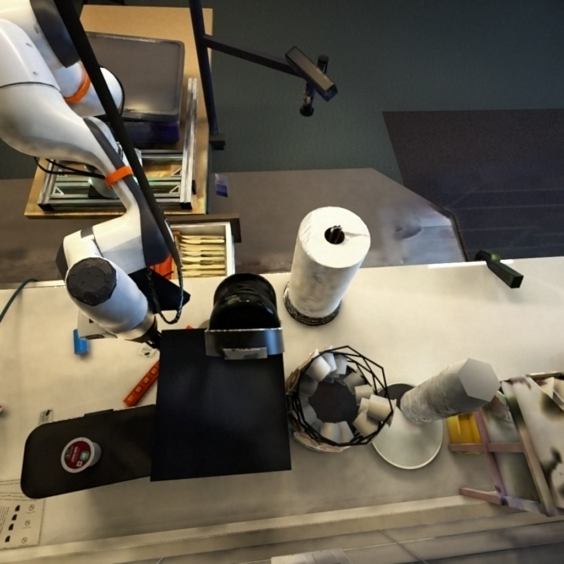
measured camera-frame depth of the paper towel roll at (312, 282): 73.9 cm
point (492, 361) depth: 93.5 cm
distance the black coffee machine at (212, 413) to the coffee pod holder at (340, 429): 31.2 cm
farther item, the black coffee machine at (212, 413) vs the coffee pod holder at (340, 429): the coffee pod holder
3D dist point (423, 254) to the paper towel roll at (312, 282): 157.3 cm
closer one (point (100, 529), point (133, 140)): point (100, 529)
